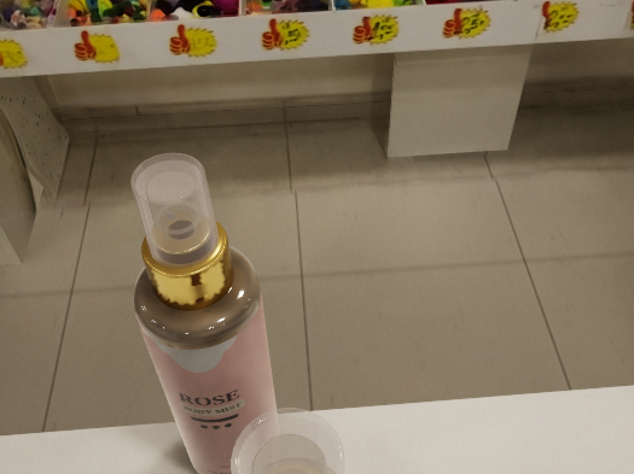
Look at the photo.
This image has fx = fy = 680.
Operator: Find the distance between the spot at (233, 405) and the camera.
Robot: The depth is 24.5 centimeters.
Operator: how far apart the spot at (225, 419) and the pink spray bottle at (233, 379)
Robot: Roughly 2.5 centimeters.
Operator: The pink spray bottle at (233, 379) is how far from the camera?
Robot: Its depth is about 23.3 centimeters.
